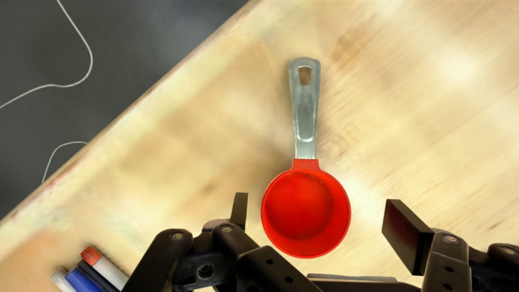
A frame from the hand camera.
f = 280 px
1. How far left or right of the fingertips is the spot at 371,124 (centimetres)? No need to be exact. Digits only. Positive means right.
+4
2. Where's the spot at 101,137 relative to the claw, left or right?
left
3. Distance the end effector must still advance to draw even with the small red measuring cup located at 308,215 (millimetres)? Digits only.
24
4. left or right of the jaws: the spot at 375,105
right
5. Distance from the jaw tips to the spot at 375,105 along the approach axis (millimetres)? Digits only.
37
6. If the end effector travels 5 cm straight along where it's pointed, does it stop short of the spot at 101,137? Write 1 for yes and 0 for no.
0
